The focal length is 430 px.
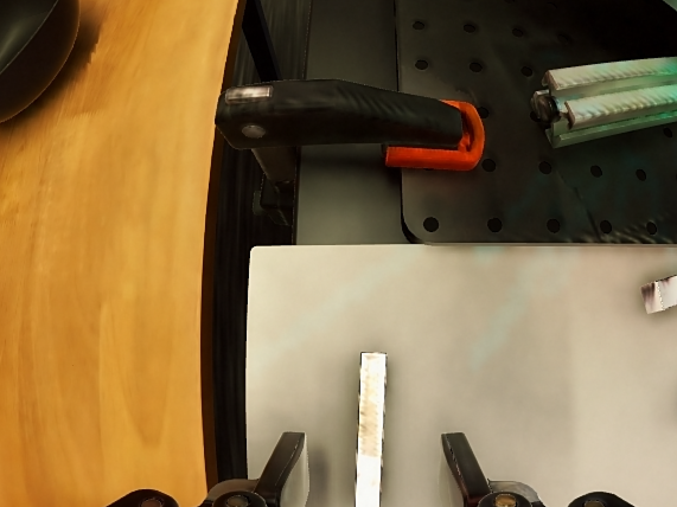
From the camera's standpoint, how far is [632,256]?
0.509 ft

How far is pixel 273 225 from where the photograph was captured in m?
1.030

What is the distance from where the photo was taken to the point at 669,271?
15.2cm

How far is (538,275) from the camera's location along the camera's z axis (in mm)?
157

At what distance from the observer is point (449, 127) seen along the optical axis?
0.484 feet

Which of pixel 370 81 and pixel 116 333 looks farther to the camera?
pixel 116 333

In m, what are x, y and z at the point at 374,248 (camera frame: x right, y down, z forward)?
(0.014, -0.002, 0.165)

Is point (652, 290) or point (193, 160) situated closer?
point (652, 290)

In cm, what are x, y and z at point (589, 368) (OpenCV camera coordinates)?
(9.9, 4.6, 14.5)

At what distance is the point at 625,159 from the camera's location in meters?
0.161

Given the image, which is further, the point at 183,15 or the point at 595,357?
the point at 183,15

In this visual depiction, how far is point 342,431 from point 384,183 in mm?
102

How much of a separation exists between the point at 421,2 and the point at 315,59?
6.2 cm

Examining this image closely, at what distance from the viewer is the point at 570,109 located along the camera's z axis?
0.464ft

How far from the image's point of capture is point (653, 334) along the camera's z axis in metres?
0.146

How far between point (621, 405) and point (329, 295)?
0.128 m

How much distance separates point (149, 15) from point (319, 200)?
0.265 m
